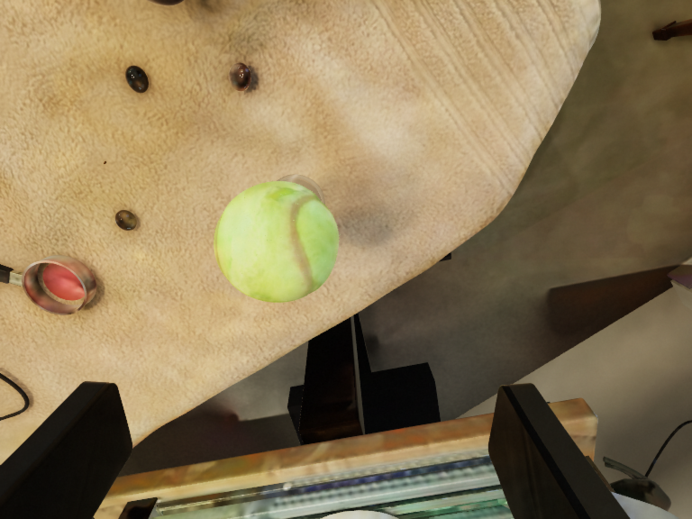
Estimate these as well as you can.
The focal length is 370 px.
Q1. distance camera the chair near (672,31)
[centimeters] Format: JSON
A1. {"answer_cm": 87.7}

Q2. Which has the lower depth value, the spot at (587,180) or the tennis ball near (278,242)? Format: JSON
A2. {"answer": "tennis ball near (278,242)"}

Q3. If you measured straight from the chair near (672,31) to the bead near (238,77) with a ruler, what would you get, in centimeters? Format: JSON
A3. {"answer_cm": 114.1}

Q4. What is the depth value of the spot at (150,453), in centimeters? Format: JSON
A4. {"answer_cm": 147.0}

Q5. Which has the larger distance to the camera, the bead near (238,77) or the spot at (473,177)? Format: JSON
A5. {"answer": "spot at (473,177)"}

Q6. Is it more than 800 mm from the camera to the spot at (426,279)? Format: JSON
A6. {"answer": true}

